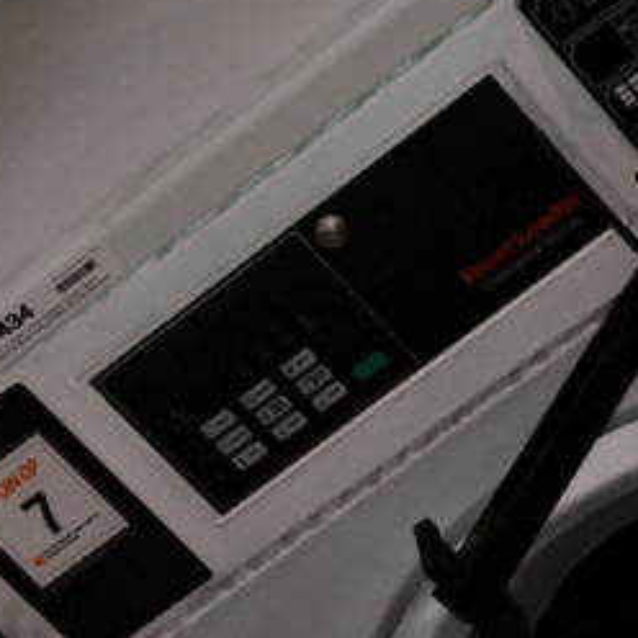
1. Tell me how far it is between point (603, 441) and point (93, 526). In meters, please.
0.34 meters
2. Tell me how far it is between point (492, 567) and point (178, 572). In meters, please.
0.67 meters
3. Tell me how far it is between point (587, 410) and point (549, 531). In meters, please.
0.59 meters
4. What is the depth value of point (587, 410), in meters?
1.50 meters
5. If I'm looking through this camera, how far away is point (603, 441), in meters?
2.09 meters
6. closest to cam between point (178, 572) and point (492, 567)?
point (492, 567)
